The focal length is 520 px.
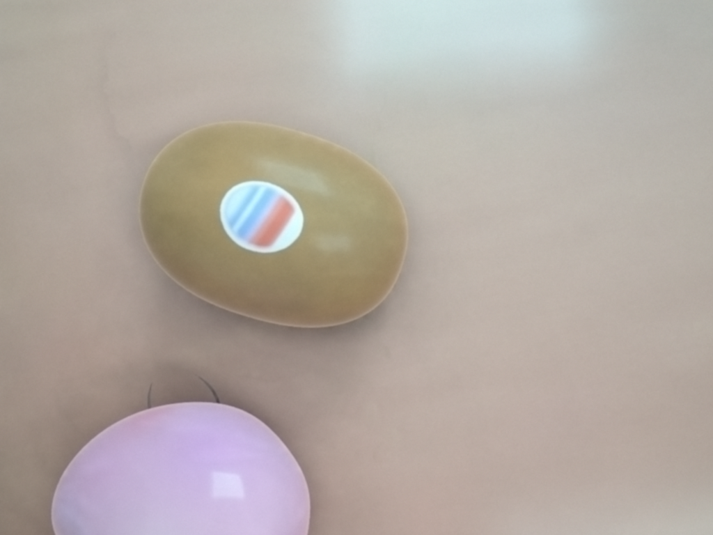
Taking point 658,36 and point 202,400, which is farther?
point 658,36

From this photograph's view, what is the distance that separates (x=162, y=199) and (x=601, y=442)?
15.6cm

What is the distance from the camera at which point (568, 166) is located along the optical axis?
0.630 feet

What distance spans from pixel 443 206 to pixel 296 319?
7.6 cm

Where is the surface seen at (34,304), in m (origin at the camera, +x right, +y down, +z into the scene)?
(-0.110, 0.012, 0.177)

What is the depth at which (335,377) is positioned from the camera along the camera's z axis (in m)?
0.175

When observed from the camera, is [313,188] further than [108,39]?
No

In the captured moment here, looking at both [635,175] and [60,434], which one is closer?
[60,434]

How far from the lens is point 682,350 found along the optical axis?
17.9cm

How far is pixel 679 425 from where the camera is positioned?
0.174 meters

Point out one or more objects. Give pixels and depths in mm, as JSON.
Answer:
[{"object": "brown kiwi", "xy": [333, 213], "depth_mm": 129}]

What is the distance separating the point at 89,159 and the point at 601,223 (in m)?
0.187

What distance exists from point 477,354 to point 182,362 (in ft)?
0.327

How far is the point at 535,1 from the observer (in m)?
0.206

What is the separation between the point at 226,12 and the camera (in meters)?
0.202

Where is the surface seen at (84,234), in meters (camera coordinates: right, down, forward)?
(-0.095, -0.012, 0.182)

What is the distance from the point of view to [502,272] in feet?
0.602

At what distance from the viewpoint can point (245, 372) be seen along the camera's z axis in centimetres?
17.4
